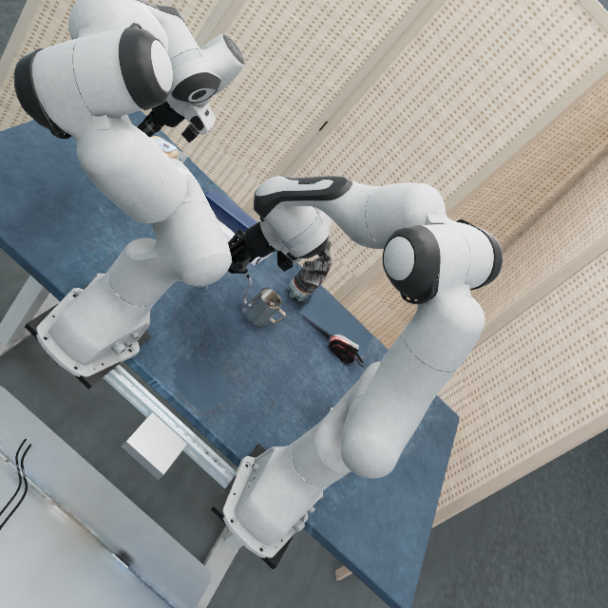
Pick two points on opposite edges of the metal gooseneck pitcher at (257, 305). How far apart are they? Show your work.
True span ≈ 10.0 cm
Edge pixels: (248, 321), (269, 288)
Span in pixels = √((269 − 248)² + (321 − 288)²) = 39 px
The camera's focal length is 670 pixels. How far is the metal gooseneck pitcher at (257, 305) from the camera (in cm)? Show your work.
Depth = focal length × true span / span in pixels = 670 × 10.0 / 39 = 171.8 cm
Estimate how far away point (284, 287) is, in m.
1.876
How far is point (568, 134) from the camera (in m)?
2.092
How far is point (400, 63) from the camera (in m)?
2.153
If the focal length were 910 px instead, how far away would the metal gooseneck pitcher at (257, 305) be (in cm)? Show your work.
Depth = focal length × true span / span in pixels = 910 × 10.0 / 39 = 233.3 cm
